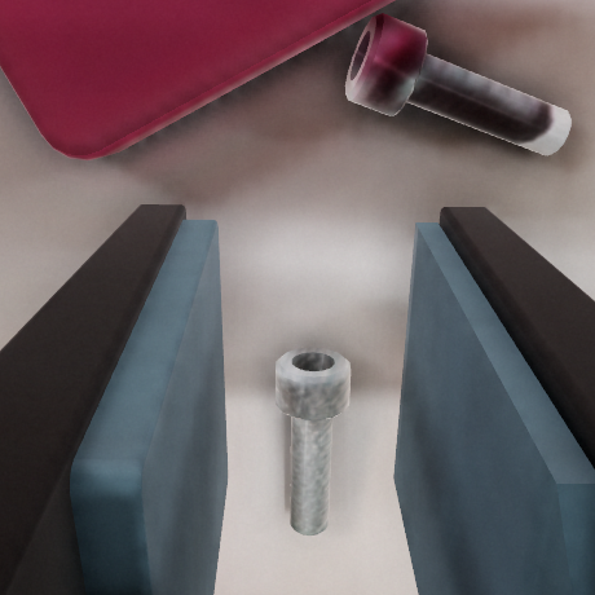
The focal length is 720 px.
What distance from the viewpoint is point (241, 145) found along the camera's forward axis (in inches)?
3.58

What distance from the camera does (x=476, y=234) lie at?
5.8 centimetres

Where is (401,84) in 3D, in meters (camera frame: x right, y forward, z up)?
(0.011, 0.080, 0.023)

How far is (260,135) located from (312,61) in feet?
0.035

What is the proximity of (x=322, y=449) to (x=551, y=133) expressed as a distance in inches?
1.87

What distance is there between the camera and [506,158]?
9.2 cm

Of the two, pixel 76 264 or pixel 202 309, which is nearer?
pixel 202 309

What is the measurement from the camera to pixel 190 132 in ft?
0.296

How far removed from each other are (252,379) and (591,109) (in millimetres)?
55

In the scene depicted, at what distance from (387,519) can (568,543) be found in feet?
0.254

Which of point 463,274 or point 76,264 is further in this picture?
point 76,264

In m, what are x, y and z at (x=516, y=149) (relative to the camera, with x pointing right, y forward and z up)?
(0.027, 0.091, 0.018)

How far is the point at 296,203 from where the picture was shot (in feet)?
0.304

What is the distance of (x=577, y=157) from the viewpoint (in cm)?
9.2

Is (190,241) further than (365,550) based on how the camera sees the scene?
No

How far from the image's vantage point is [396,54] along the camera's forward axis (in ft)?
0.259

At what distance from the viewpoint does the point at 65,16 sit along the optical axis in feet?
0.247
